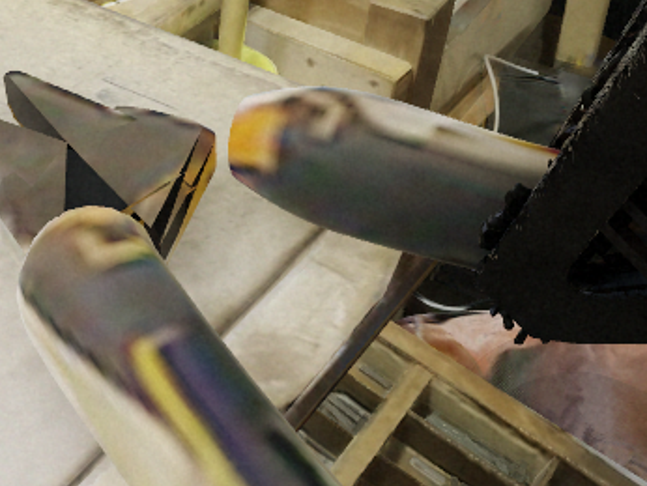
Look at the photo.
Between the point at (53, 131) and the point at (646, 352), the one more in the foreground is the point at (53, 131).
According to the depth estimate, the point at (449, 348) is 68 centimeters from the camera.
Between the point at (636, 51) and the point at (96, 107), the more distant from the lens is the point at (96, 107).
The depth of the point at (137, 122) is 18 centimeters.
